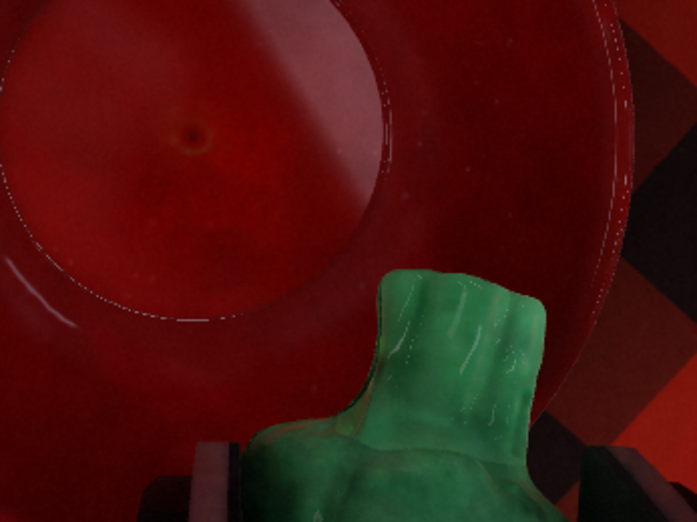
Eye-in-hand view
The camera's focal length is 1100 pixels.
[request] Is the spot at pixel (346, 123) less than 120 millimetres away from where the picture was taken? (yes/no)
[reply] No.
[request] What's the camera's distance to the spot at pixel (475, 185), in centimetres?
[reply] About 24 centimetres from the camera.
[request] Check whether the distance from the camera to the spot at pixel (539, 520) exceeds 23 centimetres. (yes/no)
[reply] No.
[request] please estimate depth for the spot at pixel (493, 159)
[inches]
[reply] Its depth is about 9 inches.
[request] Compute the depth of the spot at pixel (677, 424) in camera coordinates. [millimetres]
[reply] Around 281 millimetres.
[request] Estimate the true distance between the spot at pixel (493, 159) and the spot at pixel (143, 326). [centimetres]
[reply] Just about 9 centimetres.
